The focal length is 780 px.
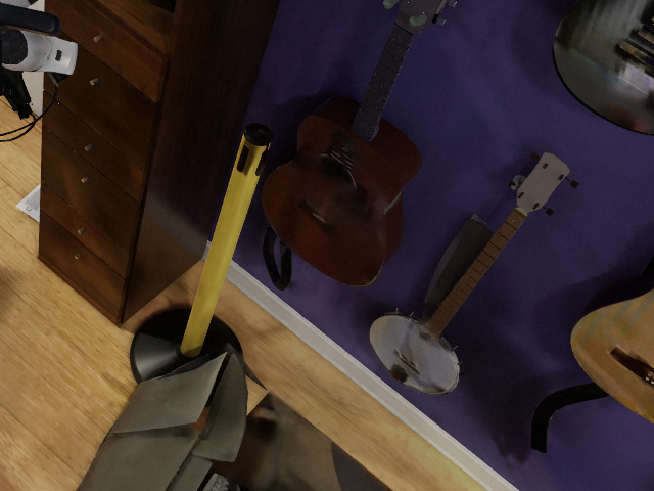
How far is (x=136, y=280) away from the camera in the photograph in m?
2.323

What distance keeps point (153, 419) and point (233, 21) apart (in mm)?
1120

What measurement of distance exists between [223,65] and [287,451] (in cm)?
118.0

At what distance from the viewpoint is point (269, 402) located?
245.0 centimetres

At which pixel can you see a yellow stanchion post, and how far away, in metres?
[157,349], 2.404 metres

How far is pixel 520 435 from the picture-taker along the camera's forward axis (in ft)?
7.500

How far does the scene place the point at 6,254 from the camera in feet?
8.205

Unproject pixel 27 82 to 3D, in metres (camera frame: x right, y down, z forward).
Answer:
(-1.074, -0.584, 2.780)

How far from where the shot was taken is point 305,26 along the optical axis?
1.908 m

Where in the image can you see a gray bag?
[155, 430]

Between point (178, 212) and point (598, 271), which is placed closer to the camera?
point (598, 271)

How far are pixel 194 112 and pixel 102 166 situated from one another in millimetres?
298

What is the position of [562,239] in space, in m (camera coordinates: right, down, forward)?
(0.552, -0.013, 1.818)

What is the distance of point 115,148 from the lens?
1.924 metres

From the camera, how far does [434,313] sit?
2047mm

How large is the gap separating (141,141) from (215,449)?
88.4cm

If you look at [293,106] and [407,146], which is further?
[293,106]

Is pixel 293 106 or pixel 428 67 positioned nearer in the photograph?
pixel 428 67

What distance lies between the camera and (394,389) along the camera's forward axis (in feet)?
8.256
